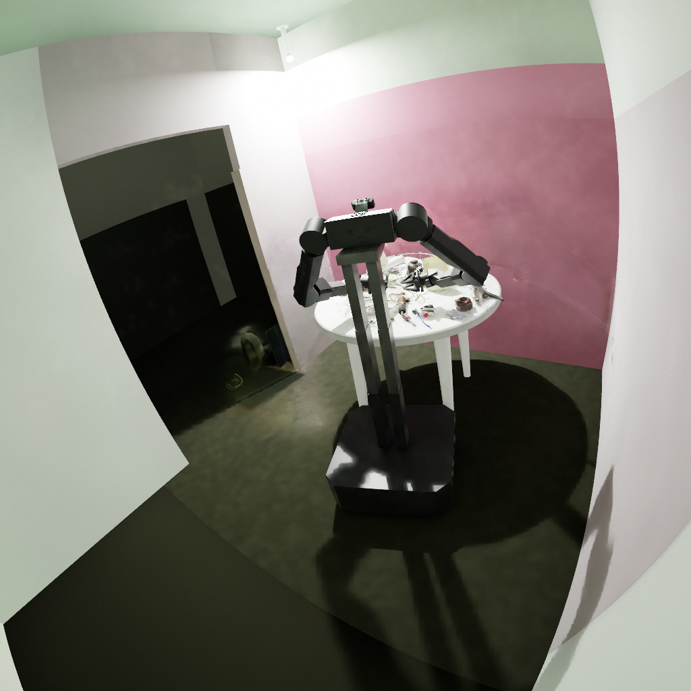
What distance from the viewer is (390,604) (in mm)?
1200

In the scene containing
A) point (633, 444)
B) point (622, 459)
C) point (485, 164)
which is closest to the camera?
point (633, 444)

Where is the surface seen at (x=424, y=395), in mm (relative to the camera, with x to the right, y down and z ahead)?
(548, 346, 2405)

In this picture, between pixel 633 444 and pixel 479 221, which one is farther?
pixel 479 221

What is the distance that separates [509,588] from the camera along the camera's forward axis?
3.679ft

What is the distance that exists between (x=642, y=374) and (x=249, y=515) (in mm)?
1965

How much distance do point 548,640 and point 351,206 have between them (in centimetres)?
302.4

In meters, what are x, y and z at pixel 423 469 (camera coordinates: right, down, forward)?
(0.364, 0.578, 1.553)

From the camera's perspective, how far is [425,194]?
2.313 metres

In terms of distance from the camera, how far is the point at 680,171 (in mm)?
489

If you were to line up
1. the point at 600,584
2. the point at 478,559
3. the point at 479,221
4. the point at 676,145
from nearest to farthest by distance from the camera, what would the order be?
1. the point at 676,145
2. the point at 600,584
3. the point at 478,559
4. the point at 479,221

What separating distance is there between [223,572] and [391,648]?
0.910 metres

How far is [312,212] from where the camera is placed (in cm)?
289.6

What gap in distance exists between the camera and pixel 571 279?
78.45 inches

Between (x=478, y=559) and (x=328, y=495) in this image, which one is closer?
(x=478, y=559)

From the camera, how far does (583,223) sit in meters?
1.765

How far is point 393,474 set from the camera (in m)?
1.566

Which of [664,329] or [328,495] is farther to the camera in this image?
[328,495]

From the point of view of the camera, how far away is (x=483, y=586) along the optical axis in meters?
1.170

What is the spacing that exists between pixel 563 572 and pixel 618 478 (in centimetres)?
53.4

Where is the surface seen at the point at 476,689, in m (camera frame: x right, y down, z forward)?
(0.476, 1.253, 0.785)

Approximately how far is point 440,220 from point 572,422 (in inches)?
64.05

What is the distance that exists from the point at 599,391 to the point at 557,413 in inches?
16.22
